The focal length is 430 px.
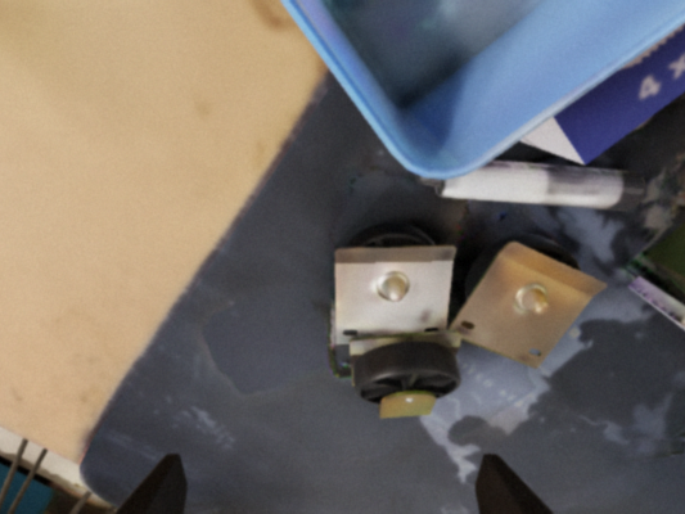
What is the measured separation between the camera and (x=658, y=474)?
278mm

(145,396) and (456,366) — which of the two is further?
(145,396)

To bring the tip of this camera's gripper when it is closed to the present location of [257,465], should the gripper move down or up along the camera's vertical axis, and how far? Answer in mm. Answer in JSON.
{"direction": "down", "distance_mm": 77}

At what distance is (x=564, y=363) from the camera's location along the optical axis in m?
0.241

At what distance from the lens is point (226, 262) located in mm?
209

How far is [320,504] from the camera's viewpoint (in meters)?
0.279

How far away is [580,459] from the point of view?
271mm

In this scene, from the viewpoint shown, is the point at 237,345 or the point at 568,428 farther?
the point at 568,428

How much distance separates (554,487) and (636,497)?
56 mm

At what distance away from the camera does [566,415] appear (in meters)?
0.256

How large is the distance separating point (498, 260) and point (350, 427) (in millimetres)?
134

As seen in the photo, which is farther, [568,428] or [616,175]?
[568,428]

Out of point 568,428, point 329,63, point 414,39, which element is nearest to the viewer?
point 329,63

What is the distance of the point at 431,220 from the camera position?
20.4cm

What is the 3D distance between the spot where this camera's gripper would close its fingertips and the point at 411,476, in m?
0.192

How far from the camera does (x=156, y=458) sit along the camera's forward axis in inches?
10.17

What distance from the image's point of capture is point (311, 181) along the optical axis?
0.638 ft

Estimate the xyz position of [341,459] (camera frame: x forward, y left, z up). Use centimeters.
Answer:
(26.4, 0.1, -12.4)

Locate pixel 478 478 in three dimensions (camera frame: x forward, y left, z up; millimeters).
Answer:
(107, -33, -54)

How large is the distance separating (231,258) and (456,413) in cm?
15.6

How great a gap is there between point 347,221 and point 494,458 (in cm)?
12.4

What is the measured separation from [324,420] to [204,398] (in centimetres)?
7.0

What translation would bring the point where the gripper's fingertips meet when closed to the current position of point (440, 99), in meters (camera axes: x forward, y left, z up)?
(0.014, -0.030, 0.095)

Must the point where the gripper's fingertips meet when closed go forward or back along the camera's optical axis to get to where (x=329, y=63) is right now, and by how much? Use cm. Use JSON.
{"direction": "back", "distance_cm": 2.8}

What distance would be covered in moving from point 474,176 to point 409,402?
0.108m

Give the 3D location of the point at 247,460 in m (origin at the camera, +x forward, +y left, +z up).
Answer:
(0.262, 0.059, -0.125)

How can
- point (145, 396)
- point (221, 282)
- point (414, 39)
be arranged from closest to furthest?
1. point (414, 39)
2. point (221, 282)
3. point (145, 396)
